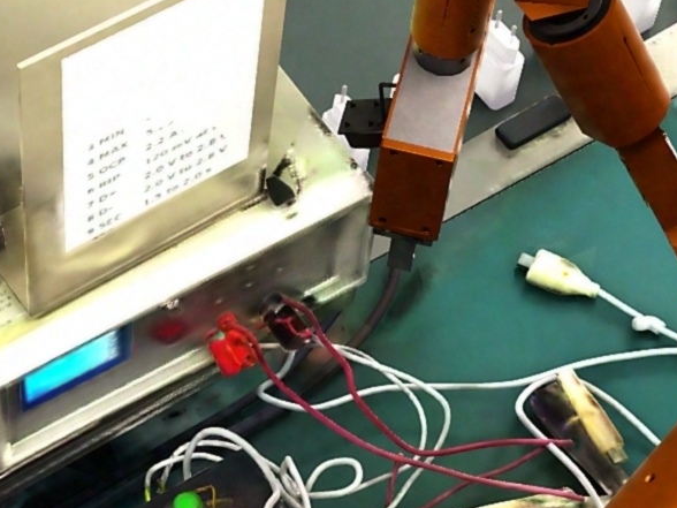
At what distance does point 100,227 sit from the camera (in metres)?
1.298

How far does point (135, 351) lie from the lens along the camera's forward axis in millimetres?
1392

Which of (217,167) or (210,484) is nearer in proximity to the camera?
(217,167)

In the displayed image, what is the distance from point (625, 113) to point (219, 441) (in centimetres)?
41.8

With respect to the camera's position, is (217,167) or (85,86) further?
(217,167)

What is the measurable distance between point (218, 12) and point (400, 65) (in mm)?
609

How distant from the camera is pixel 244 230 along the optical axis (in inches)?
54.33

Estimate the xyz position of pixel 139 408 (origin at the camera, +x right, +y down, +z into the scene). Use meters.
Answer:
(-0.133, 0.103, 1.433)

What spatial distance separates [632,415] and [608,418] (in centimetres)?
3.2

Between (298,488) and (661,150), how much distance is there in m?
0.331

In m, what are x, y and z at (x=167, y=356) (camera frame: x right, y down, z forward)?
(-0.114, 0.068, 1.424)

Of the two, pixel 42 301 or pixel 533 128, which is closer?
pixel 42 301

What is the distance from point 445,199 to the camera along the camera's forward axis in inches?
49.88

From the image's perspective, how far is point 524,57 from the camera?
1810 mm

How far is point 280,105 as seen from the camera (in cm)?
144.1

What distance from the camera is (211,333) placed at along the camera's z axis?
142.9cm

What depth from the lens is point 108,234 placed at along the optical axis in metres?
1.312
